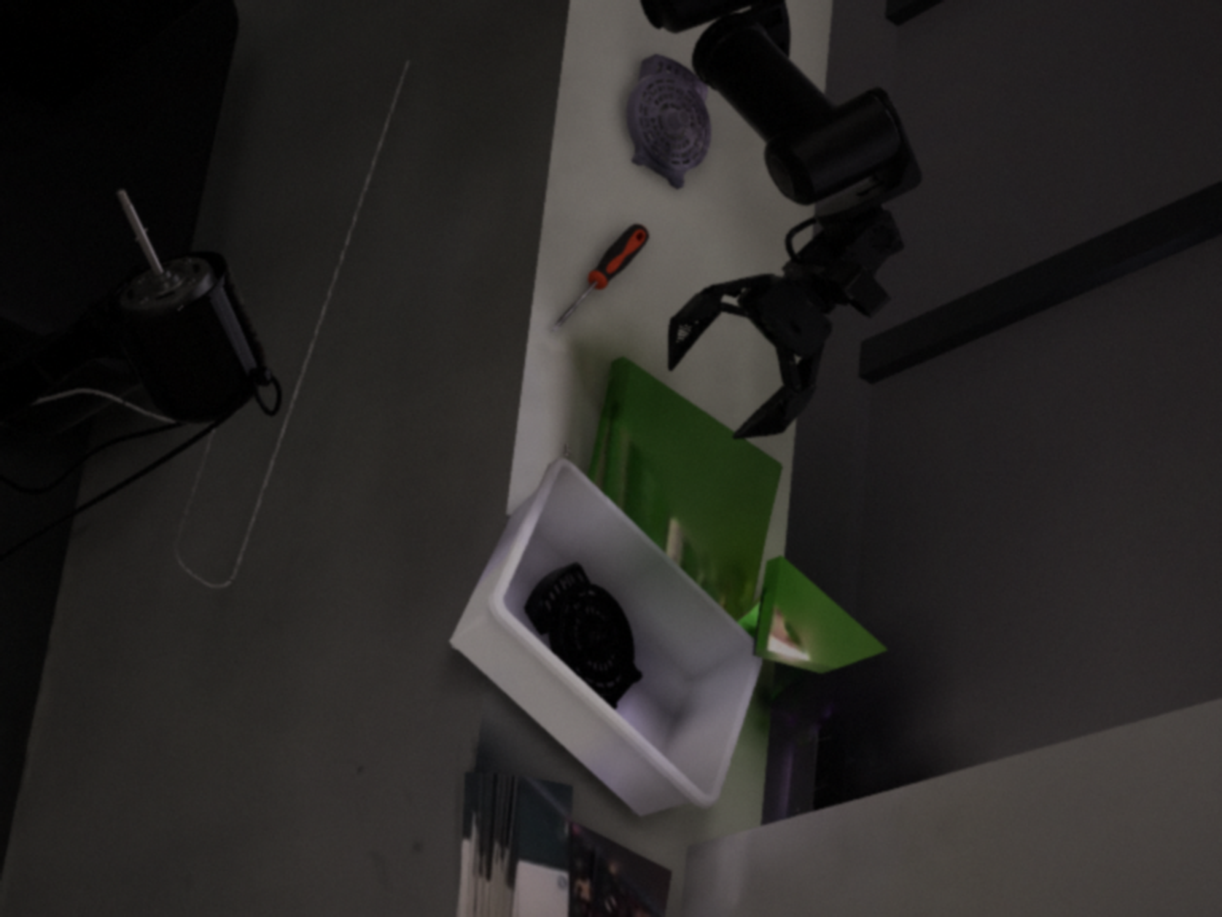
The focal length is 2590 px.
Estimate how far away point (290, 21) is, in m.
3.408
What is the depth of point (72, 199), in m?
3.101
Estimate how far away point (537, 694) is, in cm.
246.4
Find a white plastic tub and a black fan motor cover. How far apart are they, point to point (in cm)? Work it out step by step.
White plastic tub: at (710, 659), depth ≈ 265.5 cm
Black fan motor cover: at (595, 639), depth ≈ 256.3 cm
Difference in the image plane ≈ 12.0 cm
Depth difference = 265.5 − 256.3 = 9.2 cm
Straight-line distance = √(difference in the image plane² + depth difference²) = √(12.0² + 9.2²) = 15.1 cm
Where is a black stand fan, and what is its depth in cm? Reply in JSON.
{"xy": [156, 330], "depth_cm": 214.7}
